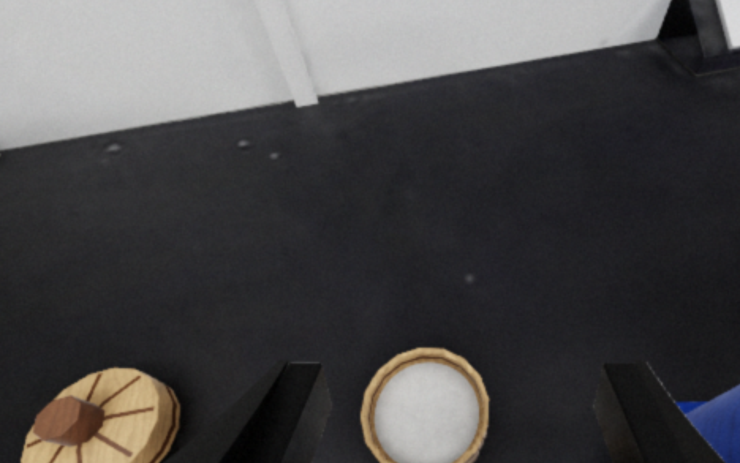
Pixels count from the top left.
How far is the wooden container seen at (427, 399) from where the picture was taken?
23.3 centimeters
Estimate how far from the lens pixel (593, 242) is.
30.7 centimeters
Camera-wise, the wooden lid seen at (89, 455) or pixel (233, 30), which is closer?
The wooden lid seen at (89, 455)
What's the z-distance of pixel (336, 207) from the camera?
38.7 centimeters
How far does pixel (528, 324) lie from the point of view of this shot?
27.6 centimeters
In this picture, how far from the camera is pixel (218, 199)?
42.1 centimeters
